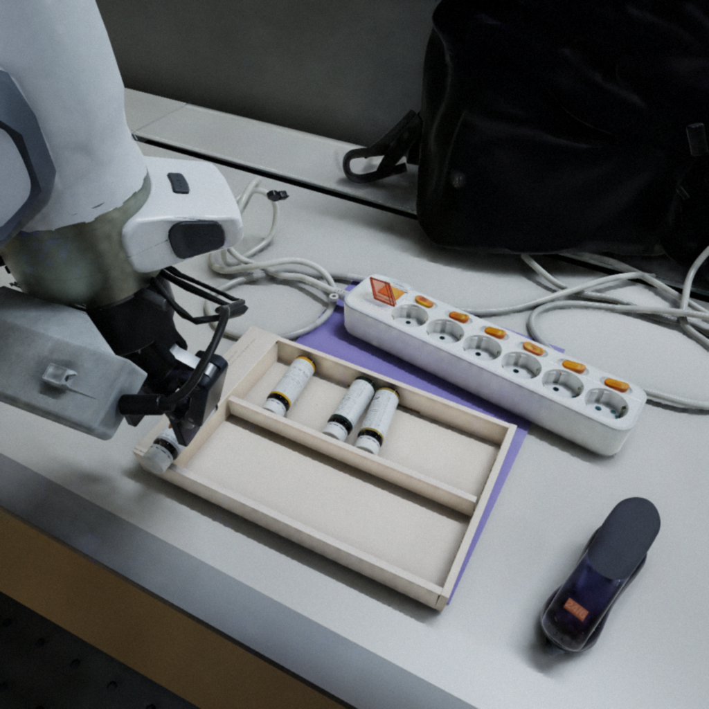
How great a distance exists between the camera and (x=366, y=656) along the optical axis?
16.99 inches

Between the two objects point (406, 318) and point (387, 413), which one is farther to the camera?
point (406, 318)

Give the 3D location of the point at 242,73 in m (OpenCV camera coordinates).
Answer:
(-0.196, -0.494, 1.069)

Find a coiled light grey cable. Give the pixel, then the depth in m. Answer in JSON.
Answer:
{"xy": [310, 276], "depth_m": 0.751}

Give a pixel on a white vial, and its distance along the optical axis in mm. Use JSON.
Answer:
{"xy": [296, 372], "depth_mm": 595}

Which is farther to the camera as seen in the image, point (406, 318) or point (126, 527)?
point (406, 318)

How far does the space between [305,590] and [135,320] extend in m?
0.244

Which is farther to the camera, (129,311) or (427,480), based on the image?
(427,480)

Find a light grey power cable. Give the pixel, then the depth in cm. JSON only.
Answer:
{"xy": [696, 314], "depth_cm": 68.5}

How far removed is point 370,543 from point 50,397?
285 millimetres

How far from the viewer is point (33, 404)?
29.1cm

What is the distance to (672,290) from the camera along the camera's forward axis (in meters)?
0.736

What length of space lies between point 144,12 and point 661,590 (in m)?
1.175

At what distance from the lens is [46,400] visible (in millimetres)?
291

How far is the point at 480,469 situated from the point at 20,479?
40.5cm

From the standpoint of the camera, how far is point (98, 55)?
0.267 metres

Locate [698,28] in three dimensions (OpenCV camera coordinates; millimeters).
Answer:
(352, -334, 622)

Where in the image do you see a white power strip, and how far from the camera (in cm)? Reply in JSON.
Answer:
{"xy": [574, 410], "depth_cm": 55.1}

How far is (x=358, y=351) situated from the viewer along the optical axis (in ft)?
2.161

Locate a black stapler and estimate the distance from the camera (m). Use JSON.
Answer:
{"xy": [565, 629], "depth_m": 0.406}

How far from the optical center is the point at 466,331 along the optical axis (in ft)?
2.055

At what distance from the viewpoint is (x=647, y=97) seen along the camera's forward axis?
2.160 ft
